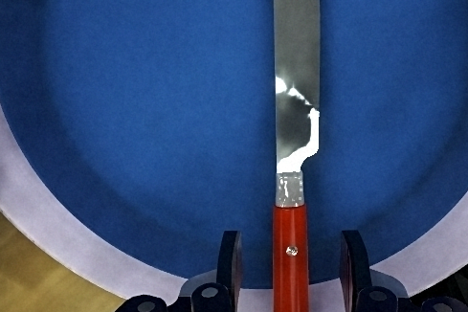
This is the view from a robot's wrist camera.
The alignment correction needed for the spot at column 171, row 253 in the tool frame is 5.6 centimeters left and 1.4 centimeters down.
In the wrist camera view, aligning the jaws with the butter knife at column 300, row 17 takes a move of 0.2 centimeters right and 9.0 centimeters up.
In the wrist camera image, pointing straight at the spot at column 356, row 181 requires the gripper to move up.
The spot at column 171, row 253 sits 6.1 centimeters from the gripper's fingertips.
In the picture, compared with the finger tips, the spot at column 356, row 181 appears higher.
